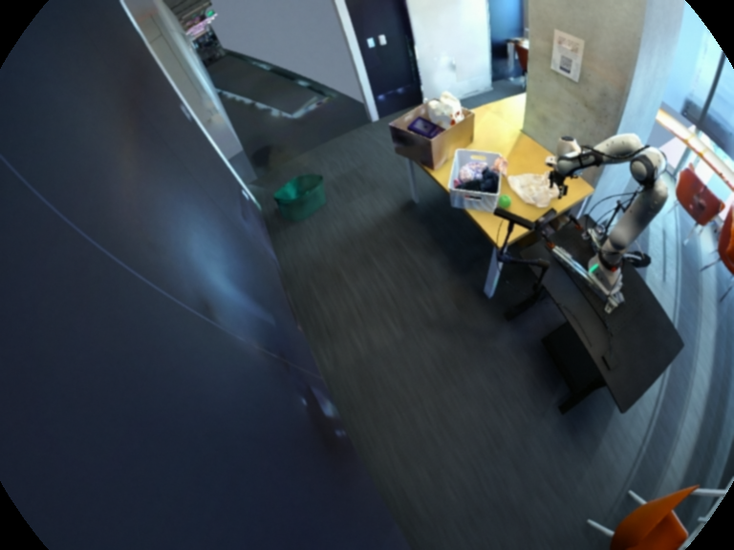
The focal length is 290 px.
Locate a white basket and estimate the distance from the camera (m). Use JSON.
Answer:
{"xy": [462, 158], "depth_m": 1.710}

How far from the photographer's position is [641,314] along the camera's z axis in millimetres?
1023

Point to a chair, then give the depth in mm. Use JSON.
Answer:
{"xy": [684, 193], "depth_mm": 1436}

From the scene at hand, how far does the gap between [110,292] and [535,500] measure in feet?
7.81

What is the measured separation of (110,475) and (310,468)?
36.01 inches

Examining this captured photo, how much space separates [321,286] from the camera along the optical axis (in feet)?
8.12

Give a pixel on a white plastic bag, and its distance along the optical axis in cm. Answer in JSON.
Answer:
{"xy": [447, 109], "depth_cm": 160.1}

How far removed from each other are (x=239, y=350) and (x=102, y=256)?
69.5cm

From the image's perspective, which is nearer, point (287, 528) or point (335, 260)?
point (287, 528)

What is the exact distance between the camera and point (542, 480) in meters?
1.31

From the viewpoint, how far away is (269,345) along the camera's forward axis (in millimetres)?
1476

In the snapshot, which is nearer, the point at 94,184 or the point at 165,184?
the point at 94,184

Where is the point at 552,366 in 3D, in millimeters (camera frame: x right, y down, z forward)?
(1307, 642, 1682)

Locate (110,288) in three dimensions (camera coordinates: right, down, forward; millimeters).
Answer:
(-673, 36, 551)

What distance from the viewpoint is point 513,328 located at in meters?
1.90

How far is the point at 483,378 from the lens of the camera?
1.79 meters

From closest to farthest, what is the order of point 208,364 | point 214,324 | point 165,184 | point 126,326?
point 126,326 < point 208,364 < point 214,324 < point 165,184

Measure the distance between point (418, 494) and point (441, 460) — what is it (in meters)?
0.28

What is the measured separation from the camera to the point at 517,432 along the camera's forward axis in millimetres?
1540

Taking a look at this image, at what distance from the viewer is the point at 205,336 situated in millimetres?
927
